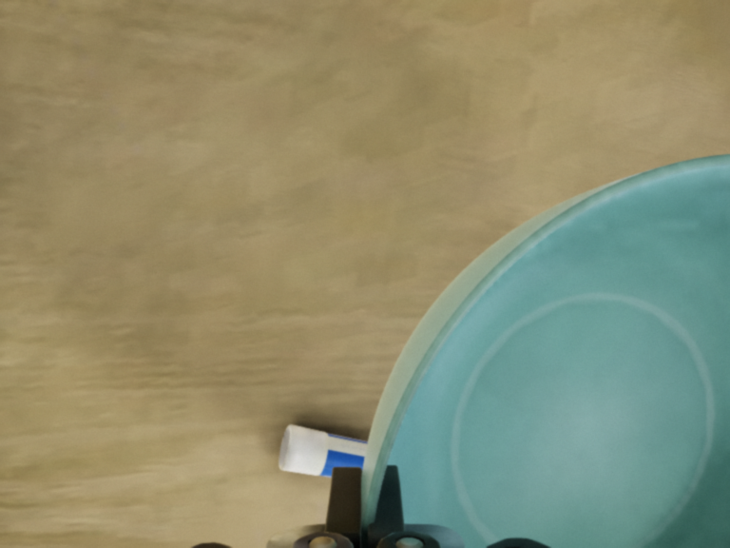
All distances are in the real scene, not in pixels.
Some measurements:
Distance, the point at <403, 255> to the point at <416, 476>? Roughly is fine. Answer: approximately 0.12 metres
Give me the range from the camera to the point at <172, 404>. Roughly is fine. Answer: approximately 0.30 metres
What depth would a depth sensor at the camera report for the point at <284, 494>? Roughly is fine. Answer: approximately 0.32 metres
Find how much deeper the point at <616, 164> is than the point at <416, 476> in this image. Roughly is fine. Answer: approximately 0.12 metres
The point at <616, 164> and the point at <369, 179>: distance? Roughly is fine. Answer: approximately 0.11 metres
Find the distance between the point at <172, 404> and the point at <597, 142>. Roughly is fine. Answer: approximately 0.21 metres
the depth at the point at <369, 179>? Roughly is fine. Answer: approximately 0.31 metres
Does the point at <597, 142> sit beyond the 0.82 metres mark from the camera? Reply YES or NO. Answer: NO
